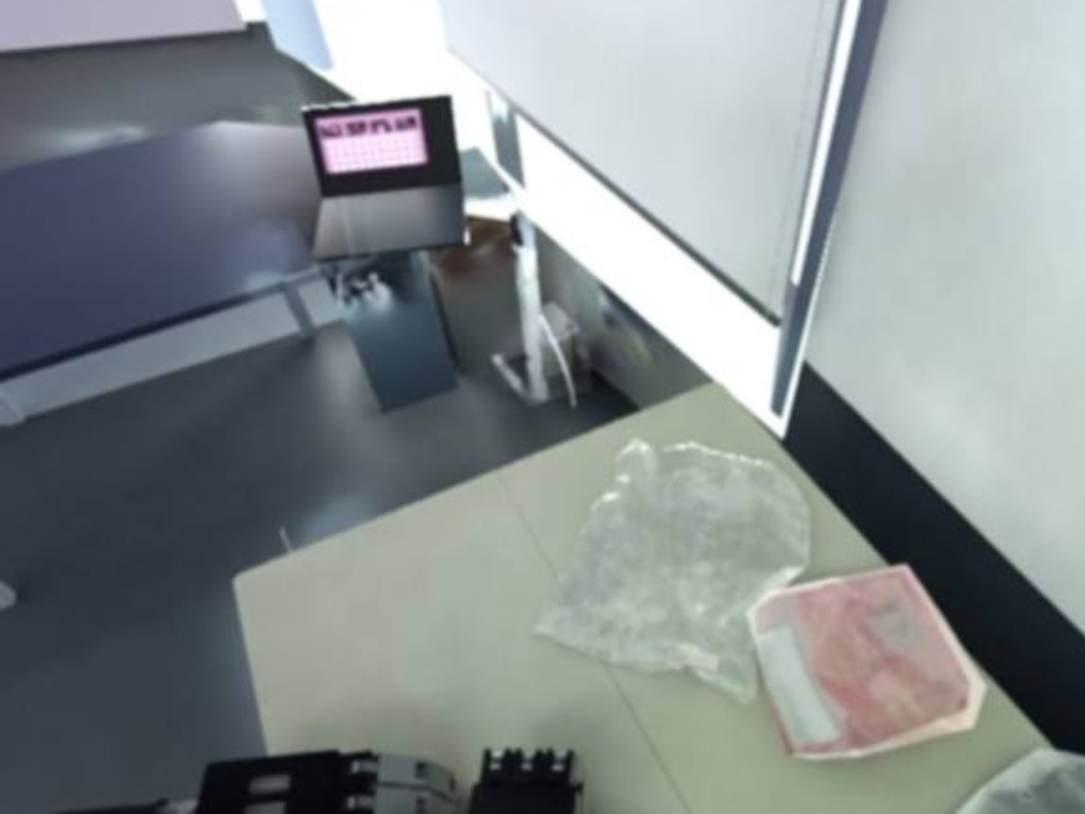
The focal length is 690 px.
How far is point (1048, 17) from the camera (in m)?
0.738
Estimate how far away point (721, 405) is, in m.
1.147
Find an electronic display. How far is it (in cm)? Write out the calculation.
Location: (417, 161)
Edge pixels: (375, 100), (390, 254)
Span in the image = sqrt((390 - 375)^2 + (254 - 100)^2) = 155 px
Actual span ≈ 36.7 cm
Distance from the camera = focal length * actual span / span in the image = 690 * 36.7 / 155 = 163.4 cm
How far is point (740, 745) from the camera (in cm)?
80.4
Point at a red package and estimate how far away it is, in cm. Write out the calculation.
Location: (834, 684)
Edge pixels: (766, 686), (956, 639)
Span in the image = sqrt((956 - 766)^2 + (686 - 639)^2) = 196 px
Actual span ≈ 23.0 cm
Distance from the camera = focal length * actual span / span in the image = 690 * 23.0 / 196 = 81.0 cm
